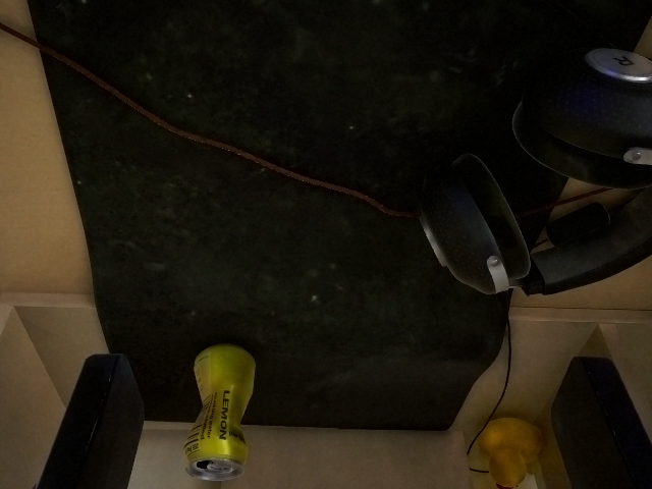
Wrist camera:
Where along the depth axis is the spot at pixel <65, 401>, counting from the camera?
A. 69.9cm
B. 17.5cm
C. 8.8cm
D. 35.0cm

A. 69.9cm

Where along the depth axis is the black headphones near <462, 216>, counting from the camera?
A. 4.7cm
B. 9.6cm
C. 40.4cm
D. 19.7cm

C. 40.4cm

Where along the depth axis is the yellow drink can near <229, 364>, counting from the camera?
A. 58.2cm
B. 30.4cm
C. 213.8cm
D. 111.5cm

A. 58.2cm

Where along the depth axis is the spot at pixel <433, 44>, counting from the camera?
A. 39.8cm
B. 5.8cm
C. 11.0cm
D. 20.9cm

A. 39.8cm

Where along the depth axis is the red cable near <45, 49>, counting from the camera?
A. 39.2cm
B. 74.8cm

A. 39.2cm

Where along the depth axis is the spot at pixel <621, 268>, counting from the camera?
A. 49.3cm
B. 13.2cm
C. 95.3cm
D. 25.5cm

A. 49.3cm

